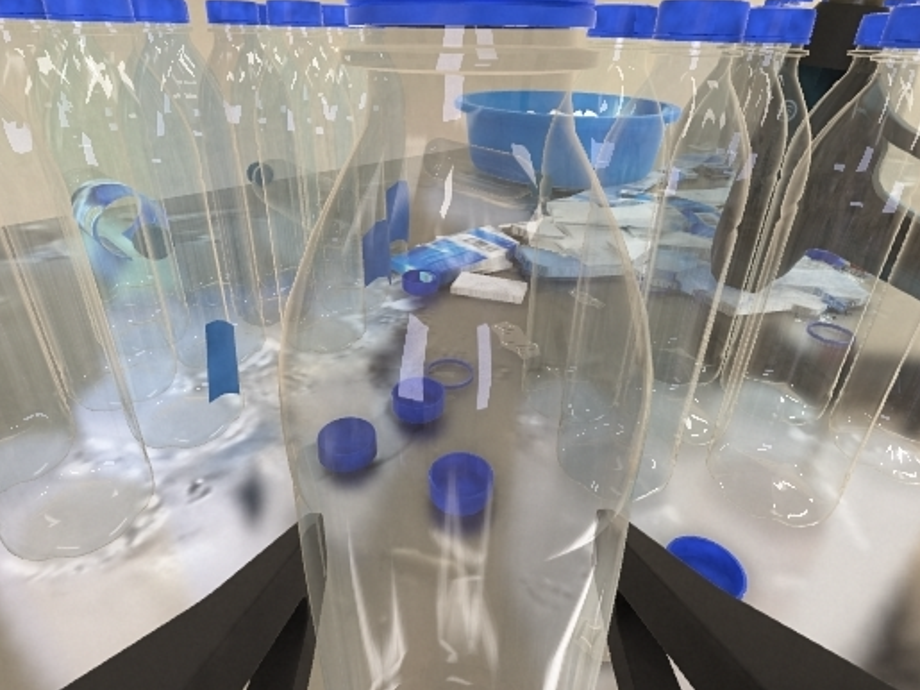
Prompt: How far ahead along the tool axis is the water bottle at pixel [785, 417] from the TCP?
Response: Along the tool axis, the water bottle at pixel [785, 417] sits beyond the tool tip by 0.100m.

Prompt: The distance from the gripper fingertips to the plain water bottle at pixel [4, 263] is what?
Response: The gap from the gripper tips to the plain water bottle at pixel [4, 263] is around 0.160m.

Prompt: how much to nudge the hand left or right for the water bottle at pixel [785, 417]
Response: Lining my fingers up with the water bottle at pixel [785, 417] takes a sideways move of 0.132m to the right.

